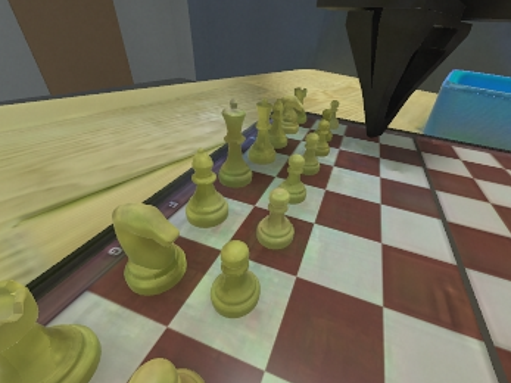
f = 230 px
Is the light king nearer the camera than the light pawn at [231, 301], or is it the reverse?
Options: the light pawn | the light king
the light pawn
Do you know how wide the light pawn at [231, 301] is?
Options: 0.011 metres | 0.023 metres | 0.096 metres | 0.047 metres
0.011 metres
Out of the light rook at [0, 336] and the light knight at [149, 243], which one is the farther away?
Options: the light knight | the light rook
the light knight
